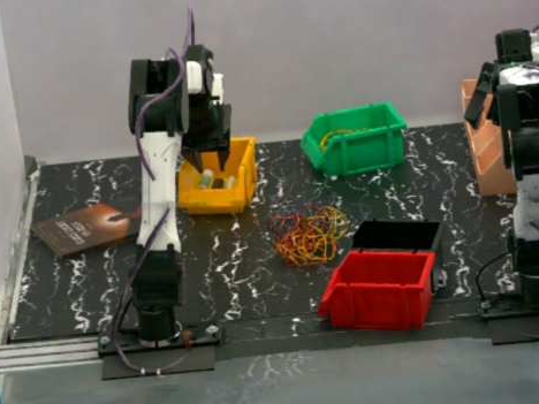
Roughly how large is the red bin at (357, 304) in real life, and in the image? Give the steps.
Actual size: about 17.1 cm
Endpoints: (327, 288), (431, 292)
Size in pixels = sqrt((431 - 327)^2 + (292 - 288)^2) = 104 px
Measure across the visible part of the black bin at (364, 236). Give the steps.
Actual size: about 15.9 cm
Endpoints: (353, 233), (443, 257)
Size in pixels = sqrt((443 - 353)^2 + (257 - 233)^2) = 93 px
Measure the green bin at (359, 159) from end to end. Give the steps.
Actual size: about 18.9 cm
Endpoints: (304, 150), (401, 131)
Size in pixels = sqrt((401 - 304)^2 + (150 - 131)^2) = 99 px
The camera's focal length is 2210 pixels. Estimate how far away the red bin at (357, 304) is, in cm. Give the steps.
Distance from the camera = focal length * actual size / size in pixels = 2210 * 17.1 / 104 = 363.4 cm
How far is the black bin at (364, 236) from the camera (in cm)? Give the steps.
Distance from the camera = focal length * actual size / size in pixels = 2210 * 15.9 / 93 = 377.8 cm
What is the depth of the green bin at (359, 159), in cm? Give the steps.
Distance from the camera = focal length * actual size / size in pixels = 2210 * 18.9 / 99 = 421.9 cm
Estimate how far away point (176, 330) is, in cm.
357.8
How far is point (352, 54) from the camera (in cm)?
421.8
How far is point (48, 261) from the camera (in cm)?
390.8
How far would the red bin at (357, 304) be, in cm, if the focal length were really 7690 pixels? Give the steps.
Distance from the camera = focal length * actual size / size in pixels = 7690 * 17.1 / 104 = 1264.4 cm
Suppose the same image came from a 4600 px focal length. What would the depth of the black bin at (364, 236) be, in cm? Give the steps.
Distance from the camera = focal length * actual size / size in pixels = 4600 * 15.9 / 93 = 786.5 cm
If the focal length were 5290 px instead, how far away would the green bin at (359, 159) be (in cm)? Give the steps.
Distance from the camera = focal length * actual size / size in pixels = 5290 * 18.9 / 99 = 1009.9 cm
